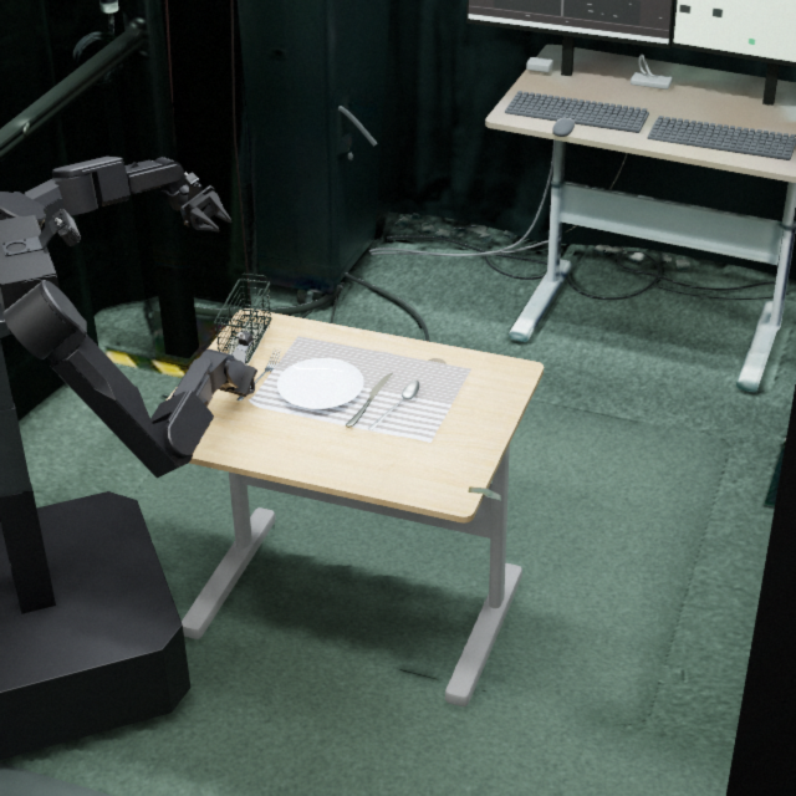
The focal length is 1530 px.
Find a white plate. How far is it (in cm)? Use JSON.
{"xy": [331, 392], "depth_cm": 357.6}
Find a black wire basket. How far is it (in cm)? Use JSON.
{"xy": [260, 331], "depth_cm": 378.3}
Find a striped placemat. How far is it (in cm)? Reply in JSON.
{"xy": [447, 379], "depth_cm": 361.5}
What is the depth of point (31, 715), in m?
3.455
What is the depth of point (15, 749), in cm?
349.5
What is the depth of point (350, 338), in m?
3.766
